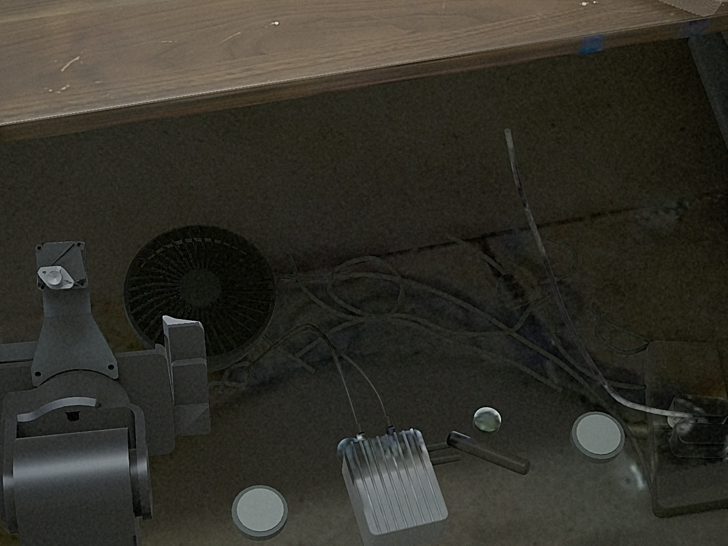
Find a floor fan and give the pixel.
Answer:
(204,292)

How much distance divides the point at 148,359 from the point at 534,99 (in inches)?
65.44

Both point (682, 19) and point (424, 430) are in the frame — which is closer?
point (682, 19)

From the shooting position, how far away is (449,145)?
7.786 ft

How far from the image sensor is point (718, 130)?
243.0 cm

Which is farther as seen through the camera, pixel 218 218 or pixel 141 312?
pixel 218 218

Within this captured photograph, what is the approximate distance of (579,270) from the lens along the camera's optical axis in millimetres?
2260

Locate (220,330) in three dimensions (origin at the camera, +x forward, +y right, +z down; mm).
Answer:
(2093, -196, 79)

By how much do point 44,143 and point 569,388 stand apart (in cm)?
86.6

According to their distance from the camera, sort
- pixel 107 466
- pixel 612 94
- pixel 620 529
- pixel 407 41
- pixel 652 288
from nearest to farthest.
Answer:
pixel 107 466 → pixel 407 41 → pixel 620 529 → pixel 652 288 → pixel 612 94

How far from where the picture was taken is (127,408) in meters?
0.810

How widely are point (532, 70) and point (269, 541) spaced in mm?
920

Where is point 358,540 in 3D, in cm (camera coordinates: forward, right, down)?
(199.5, -0.8, 34.8)

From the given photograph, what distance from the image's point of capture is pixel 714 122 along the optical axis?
2.439m

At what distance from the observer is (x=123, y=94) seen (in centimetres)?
125.8

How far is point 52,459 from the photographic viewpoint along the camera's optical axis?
2.519ft

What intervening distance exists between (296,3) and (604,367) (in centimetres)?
100.1

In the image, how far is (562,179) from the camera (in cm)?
235.3
